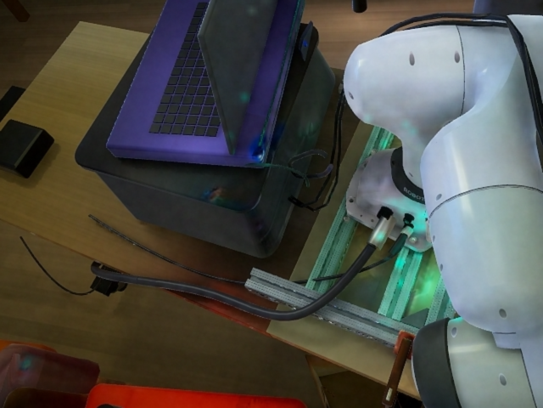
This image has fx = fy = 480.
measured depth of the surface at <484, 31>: 51 cm.
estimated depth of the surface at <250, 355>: 164 cm.
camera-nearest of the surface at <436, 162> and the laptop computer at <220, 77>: The surface at <436, 162>.
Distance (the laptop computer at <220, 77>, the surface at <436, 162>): 28 cm.
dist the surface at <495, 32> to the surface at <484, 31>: 1 cm.
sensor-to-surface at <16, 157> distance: 110 cm.
